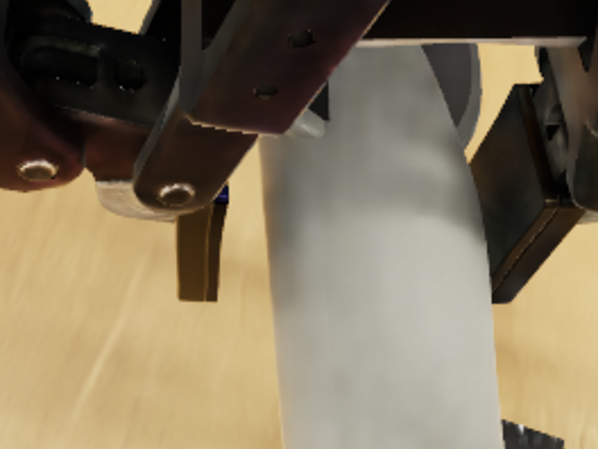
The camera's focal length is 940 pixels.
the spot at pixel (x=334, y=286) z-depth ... 14.5 centimeters.
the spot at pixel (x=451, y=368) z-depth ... 13.9 centimeters.
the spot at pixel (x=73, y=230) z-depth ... 30.0 centimeters.
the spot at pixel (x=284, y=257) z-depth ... 15.4 centimeters.
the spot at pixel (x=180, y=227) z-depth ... 13.9 centimeters.
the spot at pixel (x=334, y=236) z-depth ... 14.8 centimeters.
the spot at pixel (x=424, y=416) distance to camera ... 13.4 centimeters.
